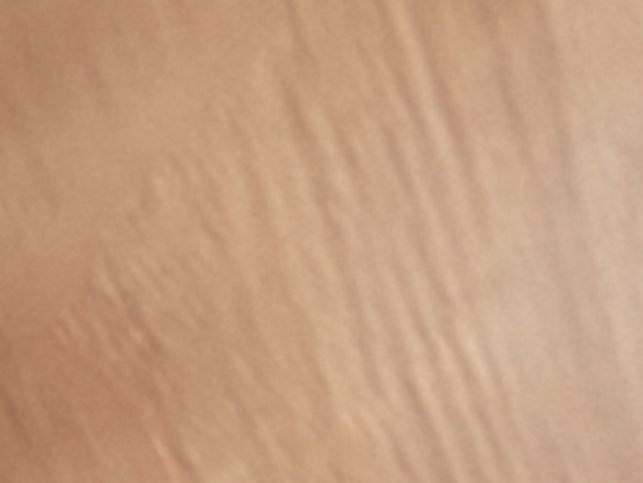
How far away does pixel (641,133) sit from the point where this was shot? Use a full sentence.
Pixel (641,133) lies at roughly 8.6 inches from the camera.
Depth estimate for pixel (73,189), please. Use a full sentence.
The distance from the camera to pixel (73,189) comes out to 8.4 inches.
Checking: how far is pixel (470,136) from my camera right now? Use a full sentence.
The z-distance from the camera to pixel (470,136) is 8.5 inches.
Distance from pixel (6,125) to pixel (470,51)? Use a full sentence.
Pixel (6,125) lies at a distance from pixel (470,51) of about 3.3 inches.
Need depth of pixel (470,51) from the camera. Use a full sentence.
Pixel (470,51) lies at roughly 8.4 inches from the camera.
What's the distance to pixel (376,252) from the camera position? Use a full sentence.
Relative to the camera, pixel (376,252) sits at a depth of 8.6 inches.
